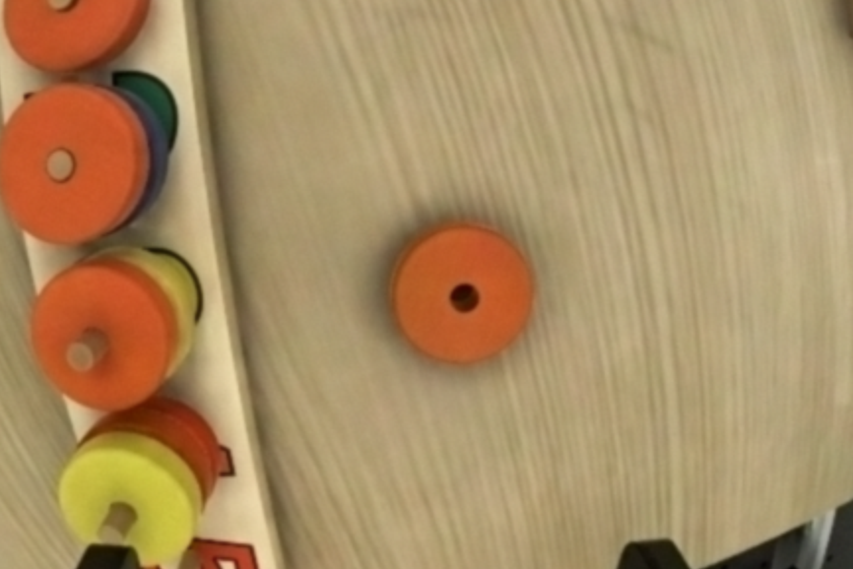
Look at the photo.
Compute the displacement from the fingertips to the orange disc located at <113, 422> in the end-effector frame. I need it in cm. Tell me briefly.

It needs 6.4 centimeters left, 0.1 centimeters up and 4.2 centimeters forward.

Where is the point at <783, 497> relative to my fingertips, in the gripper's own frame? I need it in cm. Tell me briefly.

Shift 16.3 centimeters right, 5.2 centimeters down and 7.2 centimeters forward.

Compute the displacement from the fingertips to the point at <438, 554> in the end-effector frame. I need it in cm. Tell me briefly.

It needs 2.4 centimeters right, 6.6 centimeters down and 7.3 centimeters forward.

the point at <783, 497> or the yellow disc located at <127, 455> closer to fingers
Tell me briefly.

The yellow disc located at <127, 455> sits closer.

